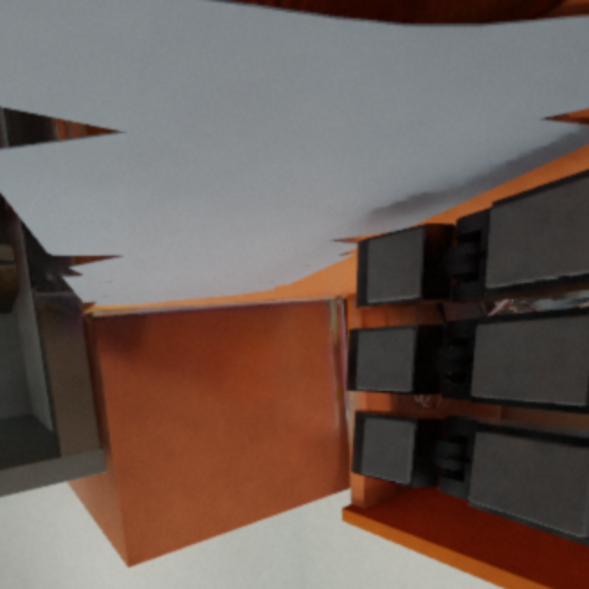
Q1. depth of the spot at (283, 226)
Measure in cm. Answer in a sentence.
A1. That's 19.4 cm.

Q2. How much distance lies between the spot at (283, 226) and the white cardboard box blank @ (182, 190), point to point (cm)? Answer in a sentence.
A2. They're about 6.8 cm apart.

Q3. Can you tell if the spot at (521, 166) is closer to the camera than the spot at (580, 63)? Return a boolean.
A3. False

